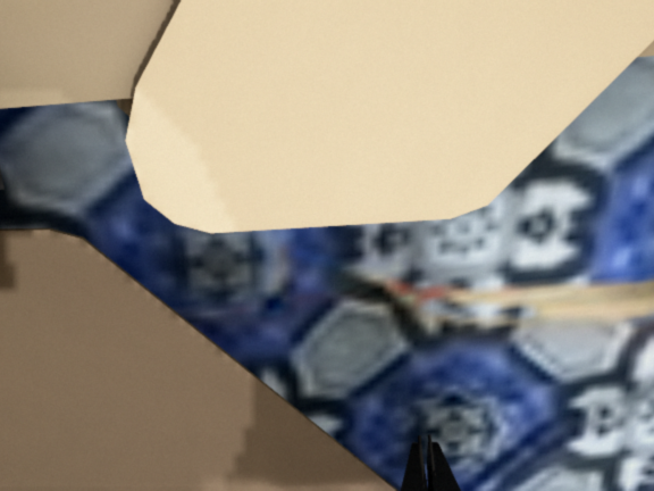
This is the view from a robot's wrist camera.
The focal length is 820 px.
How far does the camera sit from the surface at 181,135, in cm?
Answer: Seen from the camera, the surface at 181,135 lies at a depth of 9.0 cm.
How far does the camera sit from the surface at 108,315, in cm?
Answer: Seen from the camera, the surface at 108,315 lies at a depth of 12.3 cm.
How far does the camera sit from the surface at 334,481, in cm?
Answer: Seen from the camera, the surface at 334,481 lies at a depth of 14.0 cm.
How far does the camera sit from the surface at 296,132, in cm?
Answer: Seen from the camera, the surface at 296,132 lies at a depth of 9.1 cm.
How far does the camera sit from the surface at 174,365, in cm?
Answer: Seen from the camera, the surface at 174,365 lies at a depth of 12.8 cm.
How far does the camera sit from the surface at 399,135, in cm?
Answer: Seen from the camera, the surface at 399,135 lies at a depth of 9.1 cm.
